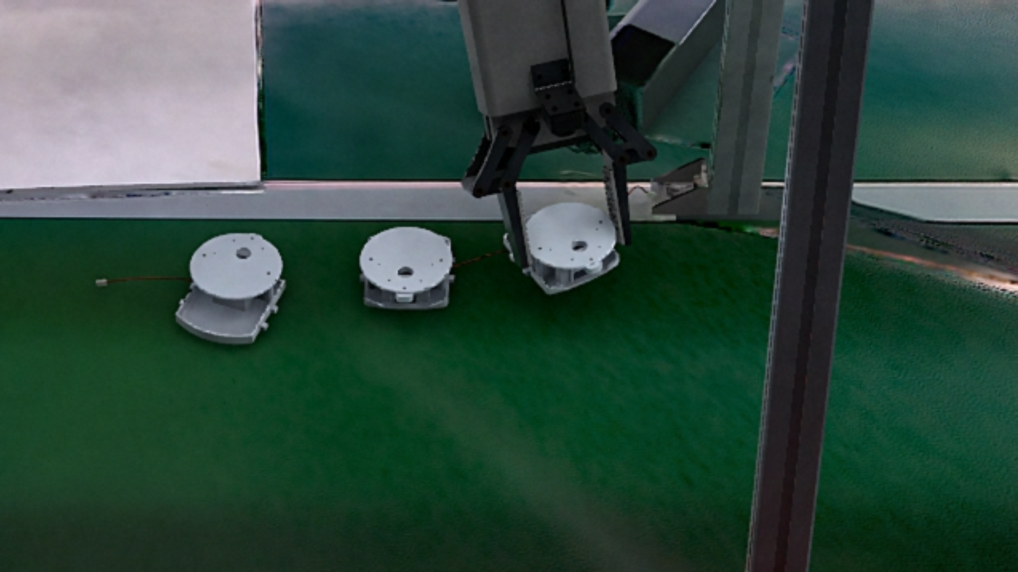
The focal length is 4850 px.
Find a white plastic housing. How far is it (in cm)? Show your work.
Position in the image: (574, 234)
Edges: (570, 203), (570, 289)
Span in the image = 289 − 203 = 86 px
True span ≈ 6.3 cm
Distance = focal length × true span ÷ span in the image = 4850 × 6.3 ÷ 86 = 355.3 cm
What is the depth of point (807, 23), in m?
2.766
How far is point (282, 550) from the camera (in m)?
3.313
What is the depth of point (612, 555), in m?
3.295
